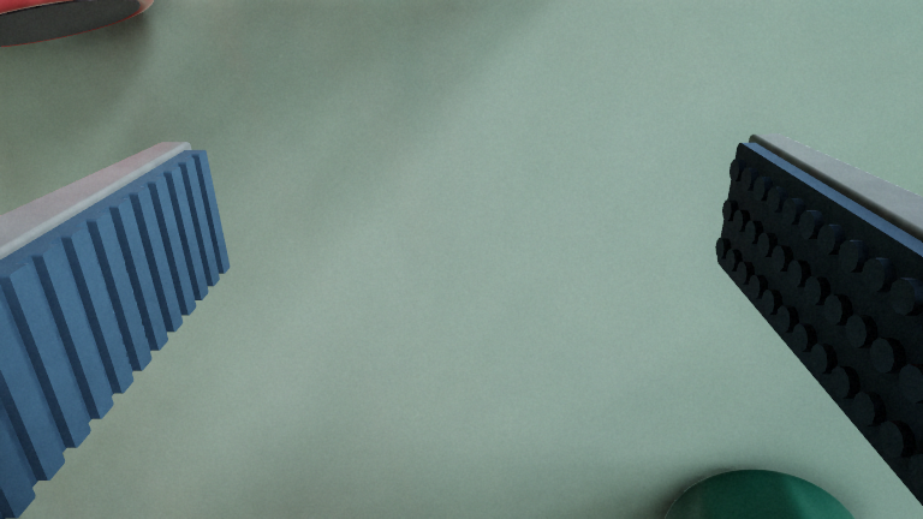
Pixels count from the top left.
The gripper must shift which way to line up with the spot at pixel (x=188, y=112), left or right?
My answer: left.
Robot hand: nearer to the spot at pixel (x=258, y=270) or to the spot at pixel (x=859, y=90)?
The spot at pixel (x=859, y=90) is nearest.
Tell me how much farther the gripper must advance to line up with the spot at pixel (x=188, y=112).
5.0 in.
